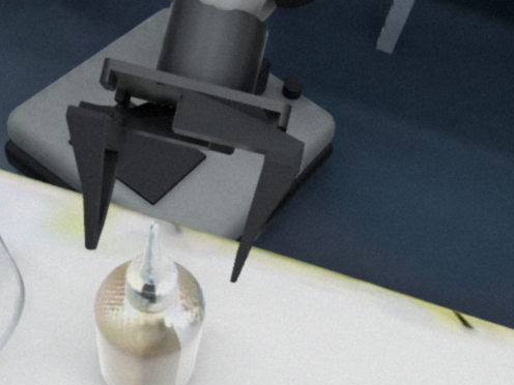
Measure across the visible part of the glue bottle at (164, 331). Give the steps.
Actual span: about 5.6 cm
Opposite edges: (96, 331), (202, 331)
Span in pixels = 202 - 96 = 106 px
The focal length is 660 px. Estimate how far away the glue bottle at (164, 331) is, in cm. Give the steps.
Depth = focal length * actual span / span in pixels = 660 * 5.6 / 106 = 34.9 cm
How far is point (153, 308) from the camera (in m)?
0.334
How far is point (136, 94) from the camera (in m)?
0.395
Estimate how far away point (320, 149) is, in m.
1.355
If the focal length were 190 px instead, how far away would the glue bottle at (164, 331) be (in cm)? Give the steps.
Depth = focal length * actual span / span in pixels = 190 * 5.6 / 106 = 10.0 cm
